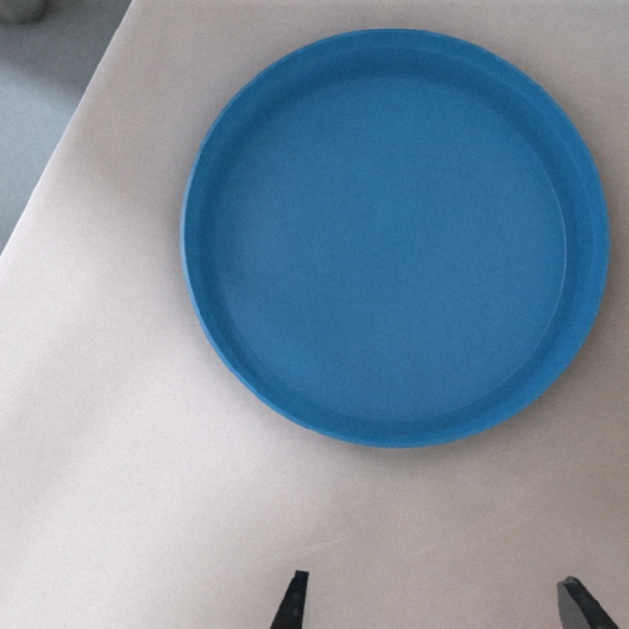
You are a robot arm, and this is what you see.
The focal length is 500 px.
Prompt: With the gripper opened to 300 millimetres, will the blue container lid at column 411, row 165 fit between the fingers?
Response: Yep

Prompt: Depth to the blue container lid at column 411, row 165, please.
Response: The blue container lid at column 411, row 165 sits about 17.1 centimetres away.

